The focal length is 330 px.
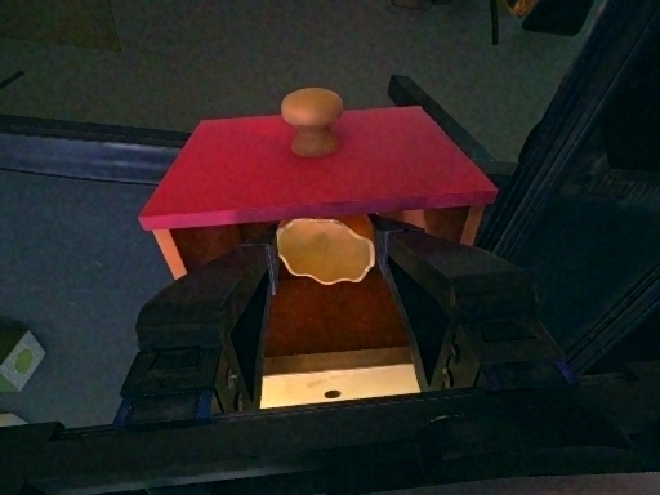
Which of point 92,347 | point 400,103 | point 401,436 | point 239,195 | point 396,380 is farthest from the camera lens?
point 400,103

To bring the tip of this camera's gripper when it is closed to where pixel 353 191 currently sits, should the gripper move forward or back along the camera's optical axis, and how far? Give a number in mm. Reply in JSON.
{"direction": "back", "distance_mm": 45}

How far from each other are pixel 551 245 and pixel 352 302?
171 mm

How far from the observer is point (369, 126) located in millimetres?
152

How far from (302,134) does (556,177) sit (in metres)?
0.165

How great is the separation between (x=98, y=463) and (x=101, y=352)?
305mm

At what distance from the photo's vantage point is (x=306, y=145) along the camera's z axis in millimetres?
128

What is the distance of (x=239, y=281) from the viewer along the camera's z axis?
0.091 metres

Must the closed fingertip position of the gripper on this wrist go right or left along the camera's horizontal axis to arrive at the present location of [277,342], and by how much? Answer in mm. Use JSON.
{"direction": "left", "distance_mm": 29}

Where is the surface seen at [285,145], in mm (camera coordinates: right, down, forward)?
(-19, -43, 140)

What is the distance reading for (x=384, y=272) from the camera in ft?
0.459

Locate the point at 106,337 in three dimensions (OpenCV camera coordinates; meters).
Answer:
(-0.198, 0.079, 0.293)

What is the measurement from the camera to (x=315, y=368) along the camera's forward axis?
0.149 metres

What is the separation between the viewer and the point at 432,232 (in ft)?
0.494

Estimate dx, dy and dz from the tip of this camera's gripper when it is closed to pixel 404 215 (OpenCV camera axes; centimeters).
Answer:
(4.7, -0.9, 4.3)

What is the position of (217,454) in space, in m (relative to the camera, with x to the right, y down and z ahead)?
(-0.021, 0.038, 0.061)

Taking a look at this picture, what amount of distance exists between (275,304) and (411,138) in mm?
139

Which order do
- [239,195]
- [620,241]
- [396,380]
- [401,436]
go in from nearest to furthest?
[401,436] → [239,195] → [396,380] → [620,241]

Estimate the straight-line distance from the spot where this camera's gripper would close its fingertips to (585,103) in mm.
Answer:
153

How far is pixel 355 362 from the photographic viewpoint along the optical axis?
0.493 ft

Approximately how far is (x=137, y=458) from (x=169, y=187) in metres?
0.083

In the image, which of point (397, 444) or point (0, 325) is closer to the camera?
point (397, 444)

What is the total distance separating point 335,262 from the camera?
0.161 m

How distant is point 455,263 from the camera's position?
0.091 metres

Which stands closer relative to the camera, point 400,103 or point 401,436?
point 401,436

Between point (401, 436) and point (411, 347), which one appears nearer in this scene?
point (401, 436)

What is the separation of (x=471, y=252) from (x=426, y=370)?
0.139 ft
